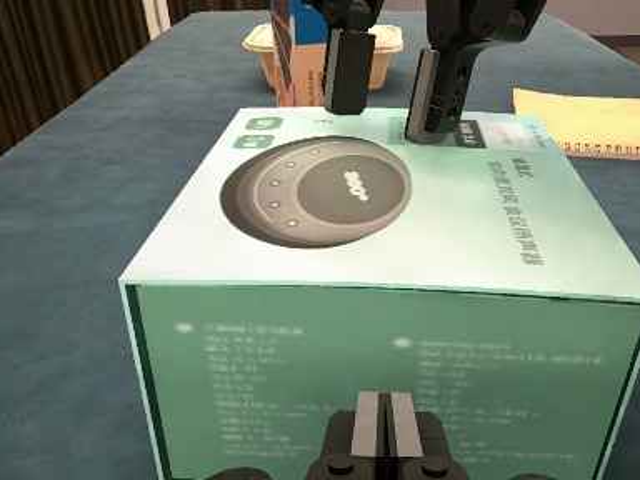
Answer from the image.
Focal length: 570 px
Prompt: How far off is the yellow spiral notebook near (627, 119) from whoever took this picture?
Response: 54.1 cm

Prompt: Distance from camera: which is greater, the spot at pixel (370, 192) or the spot at pixel (230, 25)?
Response: the spot at pixel (230, 25)

Prompt: Say which is more distant from the camera: the spot at pixel (355, 112) or the spot at pixel (407, 174).
Response: the spot at pixel (355, 112)

